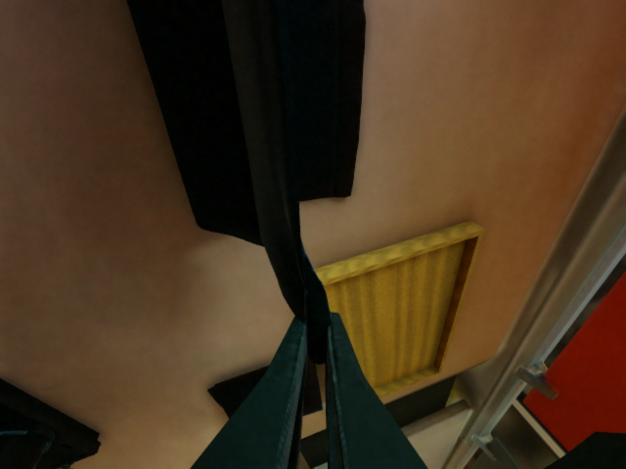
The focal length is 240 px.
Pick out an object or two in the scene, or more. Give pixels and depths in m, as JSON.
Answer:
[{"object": "black towel", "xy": [272, 148], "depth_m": 0.074}, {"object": "wooden tray wall", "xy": [359, 269], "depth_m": 0.299}]

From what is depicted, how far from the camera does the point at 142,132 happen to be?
18.8cm

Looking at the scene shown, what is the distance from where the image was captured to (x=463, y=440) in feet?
3.334

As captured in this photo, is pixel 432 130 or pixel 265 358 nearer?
pixel 432 130

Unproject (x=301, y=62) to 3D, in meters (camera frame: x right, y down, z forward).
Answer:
(-0.009, -0.135, 0.190)

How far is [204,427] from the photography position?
433 millimetres

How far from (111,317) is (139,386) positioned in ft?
0.451

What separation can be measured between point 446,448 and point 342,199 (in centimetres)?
139.7

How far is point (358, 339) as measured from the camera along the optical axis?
1.347 feet

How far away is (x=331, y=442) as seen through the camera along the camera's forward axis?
2.99 inches

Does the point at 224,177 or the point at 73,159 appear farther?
the point at 73,159

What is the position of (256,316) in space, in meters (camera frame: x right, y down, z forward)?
(-0.076, 0.110, 0.325)

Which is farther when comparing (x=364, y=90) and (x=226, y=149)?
(x=364, y=90)

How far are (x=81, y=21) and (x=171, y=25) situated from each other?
0.084 m

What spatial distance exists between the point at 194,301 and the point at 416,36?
1.131 feet

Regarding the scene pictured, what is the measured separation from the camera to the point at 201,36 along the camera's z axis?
0.113 meters

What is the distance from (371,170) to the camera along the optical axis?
0.855 feet

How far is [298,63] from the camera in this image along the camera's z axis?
189mm
